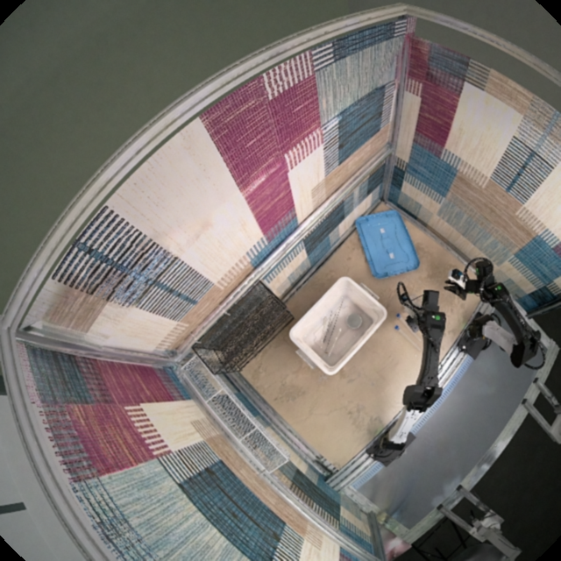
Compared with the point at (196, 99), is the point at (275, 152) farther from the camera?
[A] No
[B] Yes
[B] Yes
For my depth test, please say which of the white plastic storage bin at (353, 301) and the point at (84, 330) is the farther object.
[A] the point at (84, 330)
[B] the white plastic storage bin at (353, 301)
[B] the white plastic storage bin at (353, 301)
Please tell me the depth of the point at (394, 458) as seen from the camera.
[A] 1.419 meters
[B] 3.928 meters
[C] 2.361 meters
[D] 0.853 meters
[D] 0.853 meters
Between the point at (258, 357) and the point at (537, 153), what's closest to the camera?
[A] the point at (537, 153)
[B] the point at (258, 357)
[A] the point at (537, 153)
